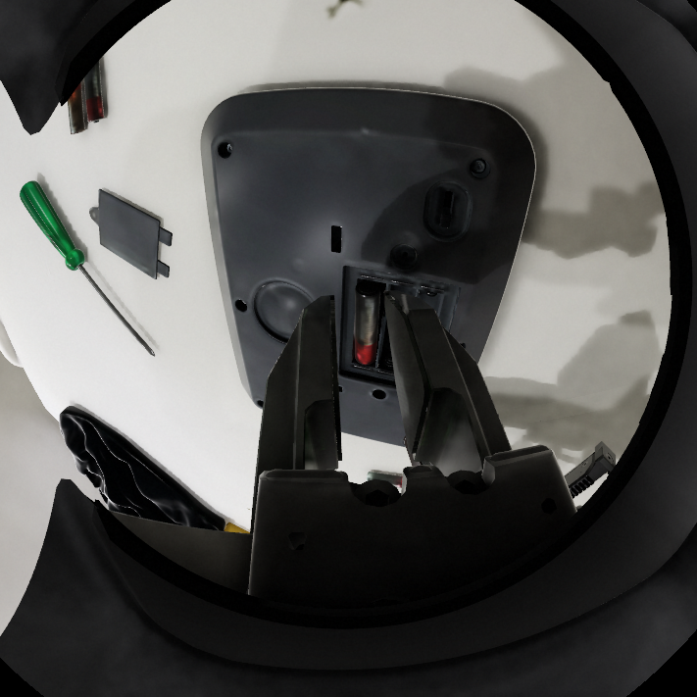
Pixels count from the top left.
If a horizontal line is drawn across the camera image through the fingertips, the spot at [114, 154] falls above it.
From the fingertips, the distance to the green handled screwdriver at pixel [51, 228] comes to 25.4 cm.
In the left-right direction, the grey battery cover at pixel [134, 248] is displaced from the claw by 13.6 cm left.
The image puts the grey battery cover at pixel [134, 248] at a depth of 18.1 cm.
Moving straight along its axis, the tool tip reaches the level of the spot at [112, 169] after 9.0 cm.
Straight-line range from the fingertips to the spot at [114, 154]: 17.3 cm.
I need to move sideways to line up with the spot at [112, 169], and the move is 14.4 cm left.
